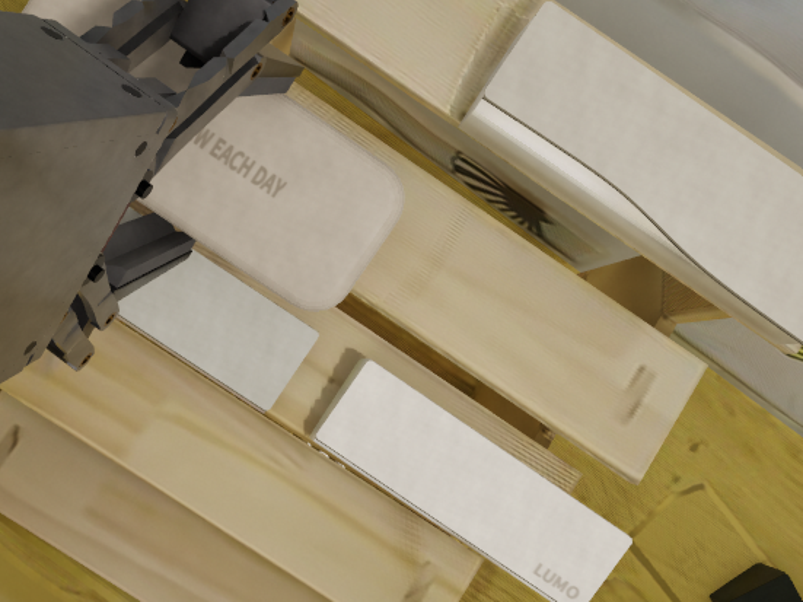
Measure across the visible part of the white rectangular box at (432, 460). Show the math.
Physical size ≈ 16.2 cm
Endpoints: (335, 395), (606, 578)
Size in the image = √((606 - 335)² + (578 - 395)²) = 327 px
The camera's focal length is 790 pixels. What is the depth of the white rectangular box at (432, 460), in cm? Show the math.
Depth = focal length × physical size / size in the image = 790 × 16.2 / 327 = 39.1 cm
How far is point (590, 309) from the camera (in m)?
0.38
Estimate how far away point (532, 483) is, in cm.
38.8
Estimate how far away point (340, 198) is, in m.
0.30
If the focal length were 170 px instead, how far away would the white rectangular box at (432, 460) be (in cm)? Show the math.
Depth = focal length × physical size / size in the image = 170 × 16.2 / 327 = 8.4 cm
